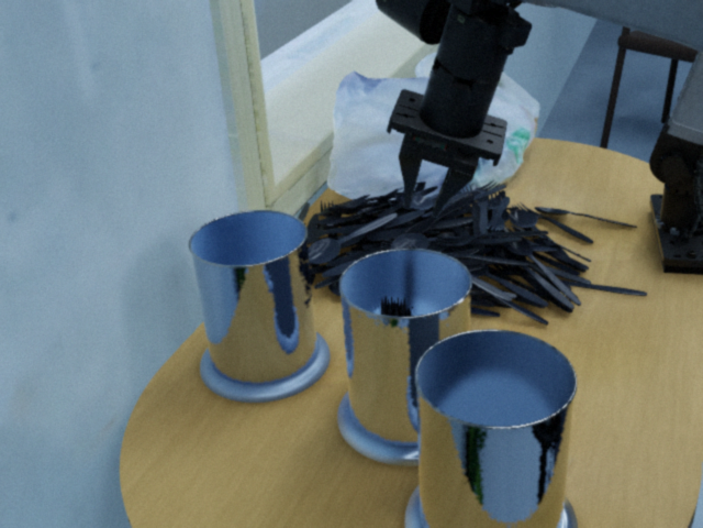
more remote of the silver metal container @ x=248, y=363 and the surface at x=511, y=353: the silver metal container @ x=248, y=363
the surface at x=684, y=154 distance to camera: 109 centimeters
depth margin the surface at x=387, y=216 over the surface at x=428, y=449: 50 centimeters
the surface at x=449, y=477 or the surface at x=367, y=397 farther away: the surface at x=367, y=397
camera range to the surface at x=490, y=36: 66 centimeters
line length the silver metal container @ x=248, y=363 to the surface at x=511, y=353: 31 centimeters
